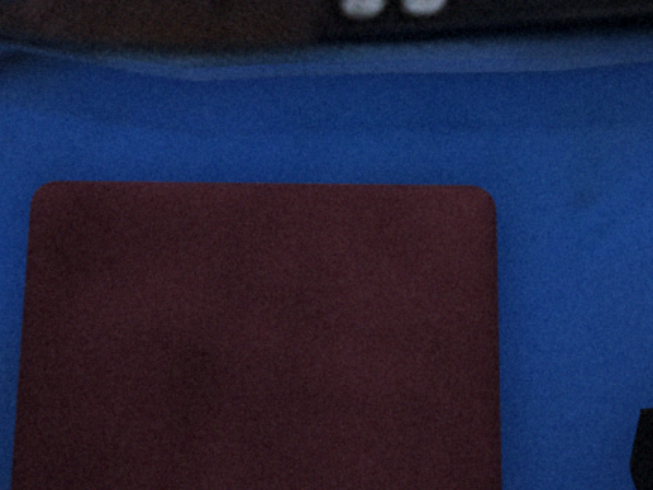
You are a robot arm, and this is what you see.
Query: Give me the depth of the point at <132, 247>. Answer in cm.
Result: 9.1 cm from the camera.
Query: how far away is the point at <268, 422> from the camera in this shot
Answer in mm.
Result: 88 mm from the camera.
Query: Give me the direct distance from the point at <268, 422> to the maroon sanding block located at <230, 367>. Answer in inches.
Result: About 0.3 in, straight-line.
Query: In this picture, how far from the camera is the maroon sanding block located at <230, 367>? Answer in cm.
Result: I'd estimate 8.9 cm.
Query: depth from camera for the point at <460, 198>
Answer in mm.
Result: Its depth is about 92 mm.
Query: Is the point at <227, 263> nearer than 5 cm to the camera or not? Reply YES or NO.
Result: NO
